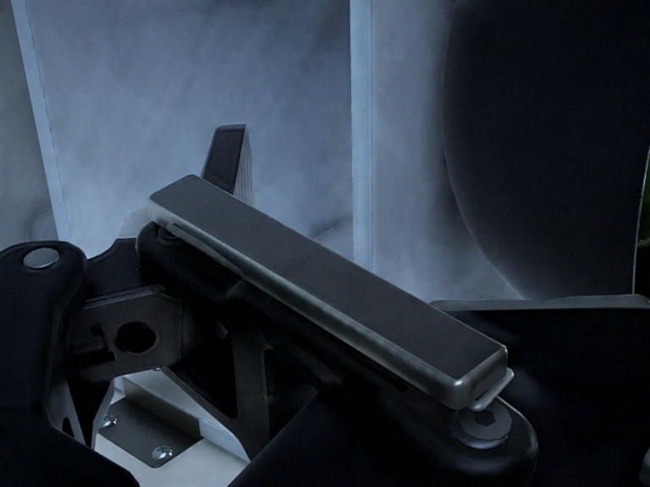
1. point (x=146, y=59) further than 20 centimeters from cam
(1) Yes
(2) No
1
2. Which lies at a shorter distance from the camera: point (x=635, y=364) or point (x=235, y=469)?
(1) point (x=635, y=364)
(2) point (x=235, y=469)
1
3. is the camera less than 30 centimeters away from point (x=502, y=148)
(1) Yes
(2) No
1
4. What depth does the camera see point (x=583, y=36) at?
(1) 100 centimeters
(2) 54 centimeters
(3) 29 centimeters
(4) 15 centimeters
4
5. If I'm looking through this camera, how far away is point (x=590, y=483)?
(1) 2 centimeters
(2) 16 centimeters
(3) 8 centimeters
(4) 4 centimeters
3
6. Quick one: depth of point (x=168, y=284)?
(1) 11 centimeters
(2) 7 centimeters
1
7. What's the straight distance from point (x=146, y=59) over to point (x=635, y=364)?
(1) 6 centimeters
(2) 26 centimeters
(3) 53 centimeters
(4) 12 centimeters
2
